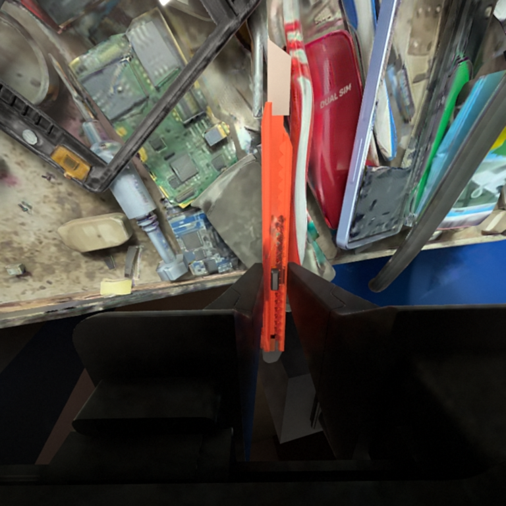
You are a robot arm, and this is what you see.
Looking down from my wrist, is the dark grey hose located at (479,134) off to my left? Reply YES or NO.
NO

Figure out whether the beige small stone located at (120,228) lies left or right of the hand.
Left!

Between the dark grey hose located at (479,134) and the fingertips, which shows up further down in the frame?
In the frame, the fingertips appear further down.

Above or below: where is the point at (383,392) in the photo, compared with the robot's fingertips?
In the photo, the point at (383,392) is below the robot's fingertips.

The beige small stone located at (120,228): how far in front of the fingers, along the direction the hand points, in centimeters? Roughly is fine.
Approximately 2 centimeters.

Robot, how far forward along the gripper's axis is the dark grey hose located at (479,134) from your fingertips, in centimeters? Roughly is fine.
Something like 3 centimeters.

